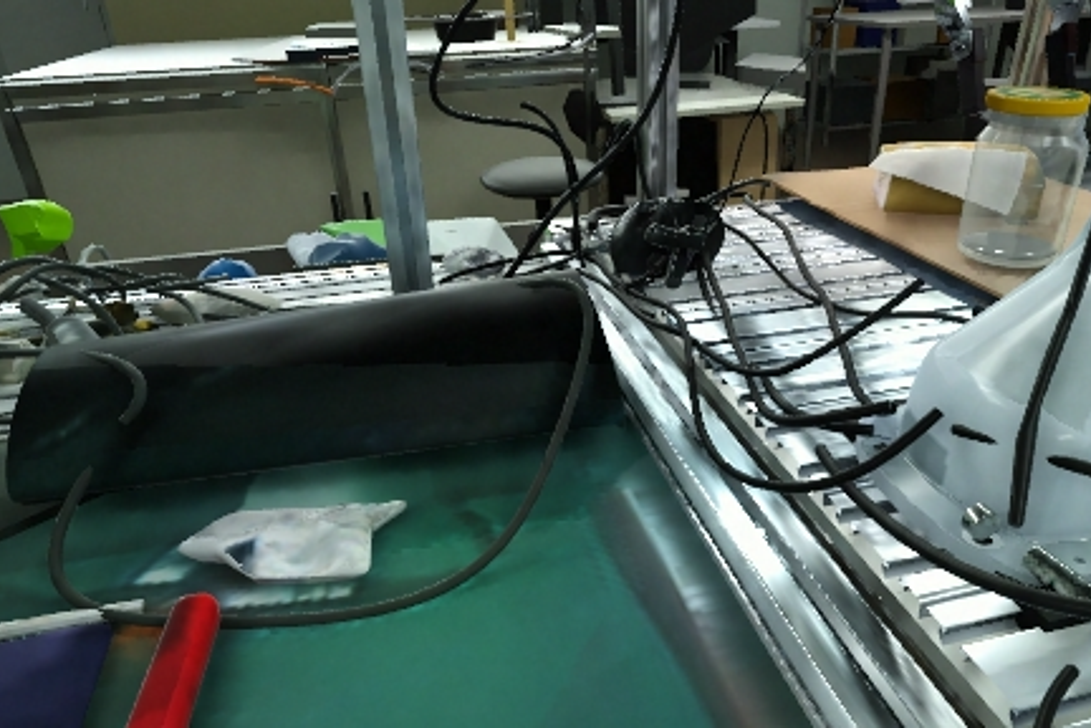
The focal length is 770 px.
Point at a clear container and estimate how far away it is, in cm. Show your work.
Pixel: (1001, 203)
Endpoints: (1007, 267), (1035, 129)
Apparent span = sqrt((1035 - 1007)^2 + (267 - 129)^2) = 141 px
Physical span ≈ 10.6 cm
Depth = focal length * physical span / apparent span = 770 * 10.6 / 141 = 57.9 cm
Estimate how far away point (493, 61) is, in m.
2.079
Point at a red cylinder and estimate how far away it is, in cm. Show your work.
Pixel: (185, 645)
Endpoints: (154, 656), (204, 673)
Apparent span = sqrt((204 - 154)^2 + (673 - 656)^2) = 53 px
Physical span ≈ 2.2 cm
Depth = focal length * physical span / apparent span = 770 * 2.2 / 53 = 32.0 cm
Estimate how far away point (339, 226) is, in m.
1.427
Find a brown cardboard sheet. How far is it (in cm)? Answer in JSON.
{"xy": [928, 231], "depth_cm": 70.3}
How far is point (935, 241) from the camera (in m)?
0.681
